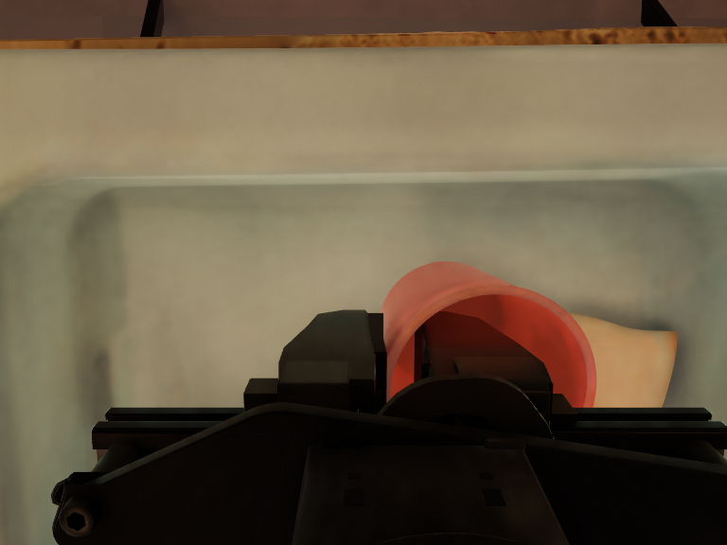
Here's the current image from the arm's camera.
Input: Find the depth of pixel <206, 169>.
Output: Pixel <206, 169> appears at a camera distance of 17.4 cm.
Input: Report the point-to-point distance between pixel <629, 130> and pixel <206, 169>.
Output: The vector from pixel <629, 130> to pixel <206, 169> has a length of 9.8 cm.
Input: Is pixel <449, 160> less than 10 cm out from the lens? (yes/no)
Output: No
